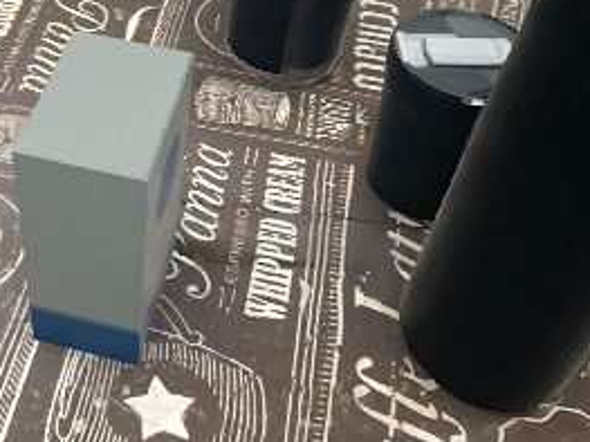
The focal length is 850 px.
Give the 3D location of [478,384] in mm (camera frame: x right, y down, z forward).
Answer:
(90, 82, 456)

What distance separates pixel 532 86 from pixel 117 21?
38.8cm

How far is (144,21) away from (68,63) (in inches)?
11.07

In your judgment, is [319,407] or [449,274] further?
[319,407]

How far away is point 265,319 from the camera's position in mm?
493

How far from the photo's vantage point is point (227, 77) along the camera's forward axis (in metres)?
0.623

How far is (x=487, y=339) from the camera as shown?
0.431 meters

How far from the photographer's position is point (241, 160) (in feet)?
1.874

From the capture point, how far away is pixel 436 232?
1.451 ft

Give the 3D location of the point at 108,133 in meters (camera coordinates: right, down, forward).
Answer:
(-0.079, -0.038, 0.358)

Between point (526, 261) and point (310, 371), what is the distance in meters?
0.141

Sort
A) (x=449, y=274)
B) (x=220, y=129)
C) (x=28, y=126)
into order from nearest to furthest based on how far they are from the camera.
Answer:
(x=28, y=126) < (x=449, y=274) < (x=220, y=129)

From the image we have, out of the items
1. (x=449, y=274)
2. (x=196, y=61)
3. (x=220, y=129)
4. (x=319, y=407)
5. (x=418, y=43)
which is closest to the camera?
(x=449, y=274)

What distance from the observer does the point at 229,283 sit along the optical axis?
19.86 inches

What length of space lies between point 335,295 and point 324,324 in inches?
0.88

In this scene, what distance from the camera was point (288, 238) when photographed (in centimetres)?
53.4

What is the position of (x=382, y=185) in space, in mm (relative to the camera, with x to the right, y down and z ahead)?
(53, -23, 551)

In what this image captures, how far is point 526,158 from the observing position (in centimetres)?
36.2

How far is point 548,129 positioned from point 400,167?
18.6 centimetres

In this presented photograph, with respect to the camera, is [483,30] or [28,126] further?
[483,30]

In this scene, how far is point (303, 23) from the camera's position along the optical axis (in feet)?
1.912

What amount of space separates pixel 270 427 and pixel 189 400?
0.144 feet
